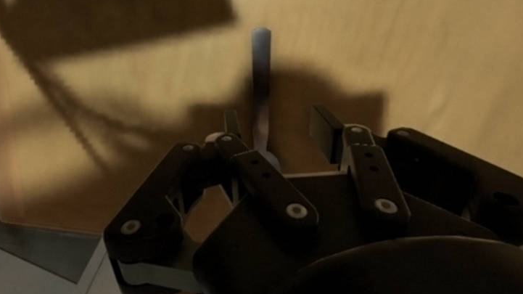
Q1. Left or right of the gripper: the spot at pixel <140, 33>?
A1. Left.

Q2. distance gripper fingertips→the spoon?
A2. 22 millimeters.

Q3. In the direction the fingers point, how far is the spot at pixel <140, 33> ahead of the jaws?
A3. 33 millimeters.

Q4. From the hand camera, give the spot at pixel <140, 33>'s vertical offset from the gripper centerline.
A4. Up: 52 millimeters.

